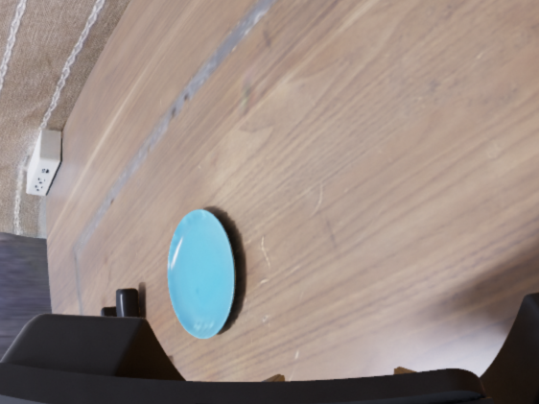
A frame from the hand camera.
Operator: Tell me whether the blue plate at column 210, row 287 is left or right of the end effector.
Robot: Pretty sure it's left.
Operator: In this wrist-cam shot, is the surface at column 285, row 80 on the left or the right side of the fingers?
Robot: Going by the photo, left.
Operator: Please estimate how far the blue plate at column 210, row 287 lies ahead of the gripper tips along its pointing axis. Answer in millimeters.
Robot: 151 mm in the pointing direction.
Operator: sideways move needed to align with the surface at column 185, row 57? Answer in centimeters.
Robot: Probably 13.2 cm left.
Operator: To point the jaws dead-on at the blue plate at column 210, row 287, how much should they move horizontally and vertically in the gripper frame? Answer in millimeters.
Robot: The gripper should go 88 mm left and 73 mm down.
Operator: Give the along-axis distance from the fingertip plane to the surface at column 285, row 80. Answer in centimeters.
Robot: About 18.3 cm along the axis.
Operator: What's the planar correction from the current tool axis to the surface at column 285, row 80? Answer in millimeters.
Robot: In gripper coordinates, pointing the fingers straight at the surface at column 285, row 80 calls for a shift of 28 mm left and 74 mm up.
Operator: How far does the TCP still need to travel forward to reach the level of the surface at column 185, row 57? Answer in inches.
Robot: 12.0 in in the pointing direction.
